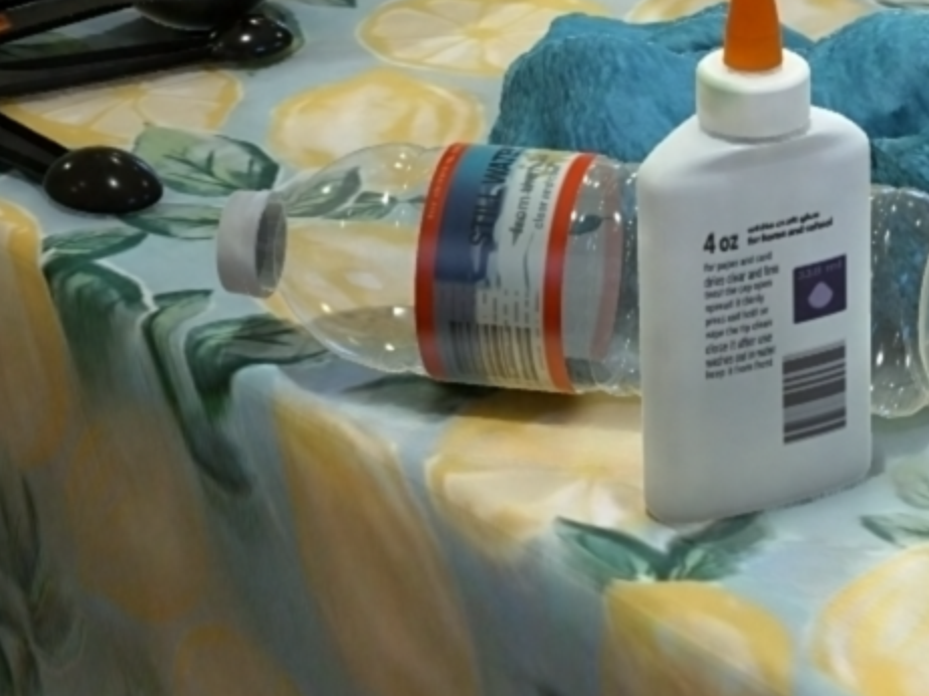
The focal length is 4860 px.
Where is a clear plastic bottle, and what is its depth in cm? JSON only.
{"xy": [543, 304], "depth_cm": 127.1}
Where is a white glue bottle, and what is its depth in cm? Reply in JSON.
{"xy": [747, 441], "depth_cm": 123.4}
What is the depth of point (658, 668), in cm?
120.7
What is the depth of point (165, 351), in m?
1.342
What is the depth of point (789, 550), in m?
1.228
